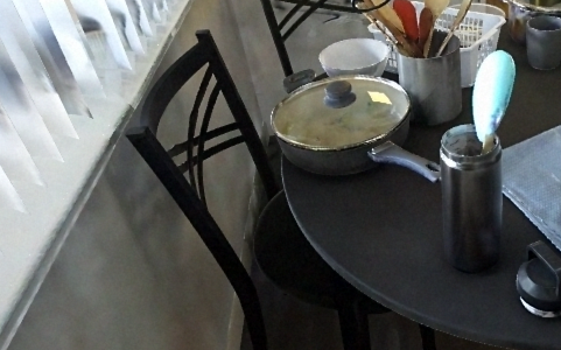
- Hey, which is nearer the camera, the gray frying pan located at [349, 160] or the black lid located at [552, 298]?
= black lid
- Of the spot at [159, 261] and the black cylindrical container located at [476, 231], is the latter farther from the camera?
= no
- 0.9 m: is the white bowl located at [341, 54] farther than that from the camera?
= yes
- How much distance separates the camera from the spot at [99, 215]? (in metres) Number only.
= 1.05
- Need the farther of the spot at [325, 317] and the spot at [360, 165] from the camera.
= spot at [325, 317]
